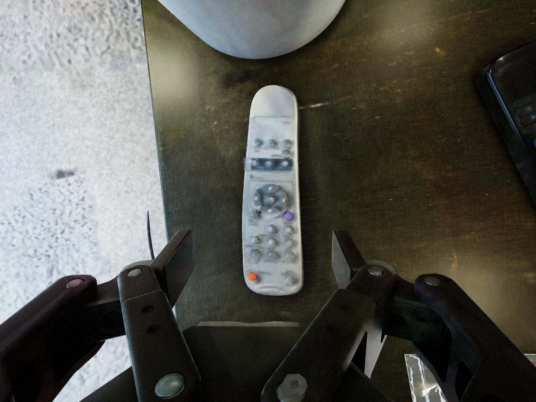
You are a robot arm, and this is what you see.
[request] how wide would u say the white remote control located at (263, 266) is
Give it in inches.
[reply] Approximately 1.8 inches
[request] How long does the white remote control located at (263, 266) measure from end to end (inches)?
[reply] Approximately 6.5 inches
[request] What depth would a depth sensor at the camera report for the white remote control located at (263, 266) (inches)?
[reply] Approximately 9.4 inches
